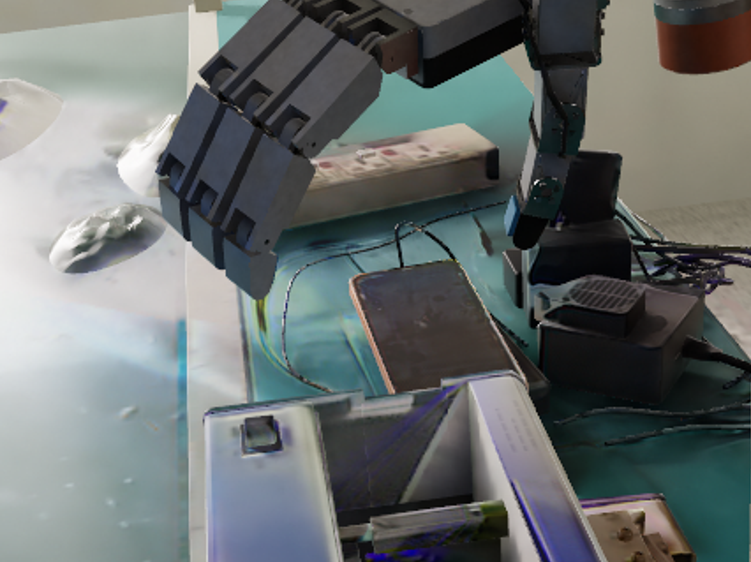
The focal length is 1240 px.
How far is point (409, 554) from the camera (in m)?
0.43
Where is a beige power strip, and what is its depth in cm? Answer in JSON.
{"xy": [469, 161], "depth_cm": 102.0}
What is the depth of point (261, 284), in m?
0.68
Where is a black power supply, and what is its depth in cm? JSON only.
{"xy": [577, 339], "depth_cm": 72.6}
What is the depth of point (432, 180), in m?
1.02
